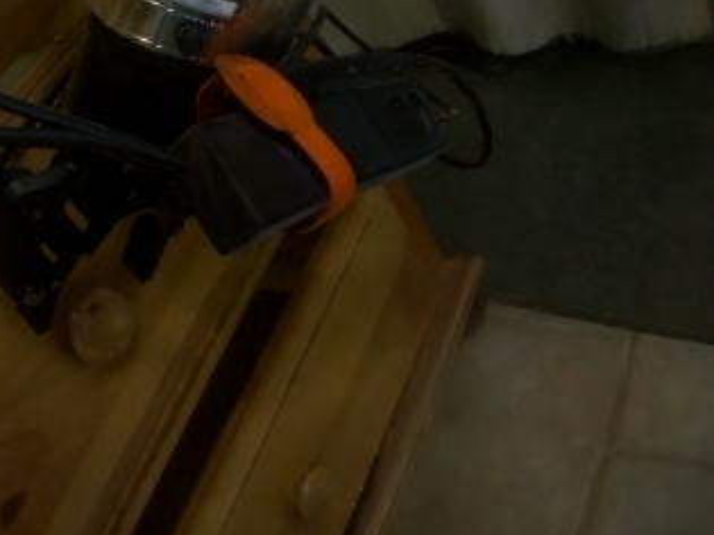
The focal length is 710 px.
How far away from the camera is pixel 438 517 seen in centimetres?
73.6

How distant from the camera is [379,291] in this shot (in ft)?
2.04

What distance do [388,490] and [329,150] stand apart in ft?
1.78

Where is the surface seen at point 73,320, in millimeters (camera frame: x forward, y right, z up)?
(374, -158, -27)

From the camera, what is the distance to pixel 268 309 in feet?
2.62

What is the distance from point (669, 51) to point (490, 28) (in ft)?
0.99

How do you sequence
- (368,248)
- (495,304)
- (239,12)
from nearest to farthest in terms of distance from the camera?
(239,12)
(368,248)
(495,304)

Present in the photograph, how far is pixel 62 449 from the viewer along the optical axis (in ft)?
1.26

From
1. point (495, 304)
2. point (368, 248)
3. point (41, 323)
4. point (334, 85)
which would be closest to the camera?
point (334, 85)

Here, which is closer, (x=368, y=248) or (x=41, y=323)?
(x=41, y=323)

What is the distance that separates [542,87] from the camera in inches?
44.09

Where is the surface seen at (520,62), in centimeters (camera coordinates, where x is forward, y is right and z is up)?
(118.9, 28.6, 36.2)

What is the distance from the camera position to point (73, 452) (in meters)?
0.39

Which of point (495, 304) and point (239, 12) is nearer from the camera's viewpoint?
point (239, 12)

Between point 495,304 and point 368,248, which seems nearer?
point 368,248

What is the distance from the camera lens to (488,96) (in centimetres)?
116.2

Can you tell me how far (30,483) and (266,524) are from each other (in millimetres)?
196

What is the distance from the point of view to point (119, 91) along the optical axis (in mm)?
249

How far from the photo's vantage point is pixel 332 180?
22.6 centimetres

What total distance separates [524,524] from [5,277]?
58.9 centimetres

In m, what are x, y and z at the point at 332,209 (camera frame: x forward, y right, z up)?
(0.232, -0.008, 0.019)

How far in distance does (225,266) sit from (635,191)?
0.62 meters

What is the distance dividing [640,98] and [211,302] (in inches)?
31.48
